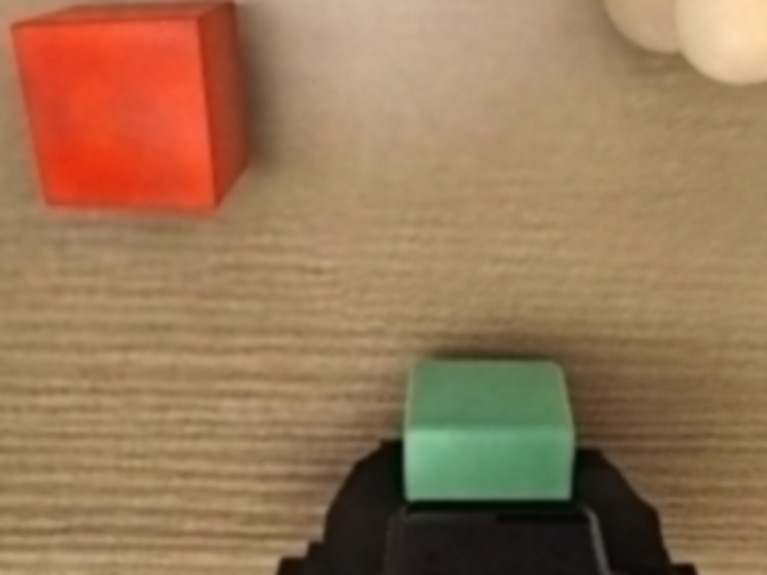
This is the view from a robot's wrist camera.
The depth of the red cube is 0.158 m.
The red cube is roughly 0.037 m across.
